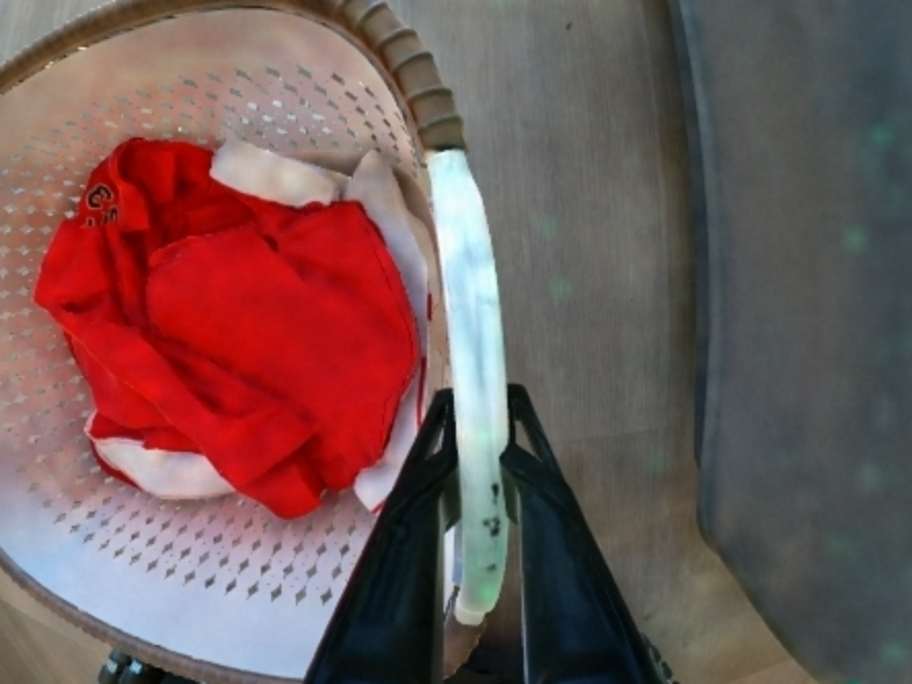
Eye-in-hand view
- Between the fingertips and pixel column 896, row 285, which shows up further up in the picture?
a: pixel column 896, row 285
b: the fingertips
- a
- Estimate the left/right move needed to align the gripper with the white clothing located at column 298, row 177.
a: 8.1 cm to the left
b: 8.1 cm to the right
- a
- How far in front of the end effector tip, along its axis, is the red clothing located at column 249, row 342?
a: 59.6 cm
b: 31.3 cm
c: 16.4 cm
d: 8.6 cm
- d
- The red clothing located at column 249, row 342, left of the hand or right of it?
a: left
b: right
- a
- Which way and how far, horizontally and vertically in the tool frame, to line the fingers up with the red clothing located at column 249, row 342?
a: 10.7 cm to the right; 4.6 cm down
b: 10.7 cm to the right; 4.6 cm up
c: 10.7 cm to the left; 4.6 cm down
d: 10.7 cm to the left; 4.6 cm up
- c
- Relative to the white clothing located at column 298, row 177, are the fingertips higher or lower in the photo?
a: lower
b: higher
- a
